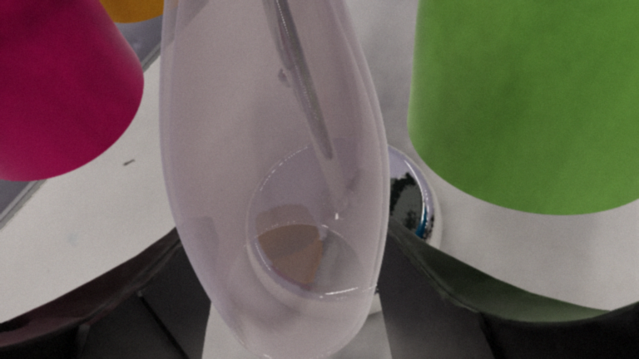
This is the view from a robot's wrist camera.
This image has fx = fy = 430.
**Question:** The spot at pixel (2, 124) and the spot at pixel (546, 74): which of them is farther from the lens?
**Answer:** spot at pixel (2, 124)

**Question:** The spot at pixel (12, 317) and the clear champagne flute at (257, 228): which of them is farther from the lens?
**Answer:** spot at pixel (12, 317)

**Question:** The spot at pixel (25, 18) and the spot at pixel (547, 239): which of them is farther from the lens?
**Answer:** spot at pixel (547, 239)

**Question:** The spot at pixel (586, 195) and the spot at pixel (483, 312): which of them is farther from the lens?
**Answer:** spot at pixel (586, 195)

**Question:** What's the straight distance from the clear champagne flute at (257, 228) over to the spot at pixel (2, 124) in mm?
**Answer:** 119

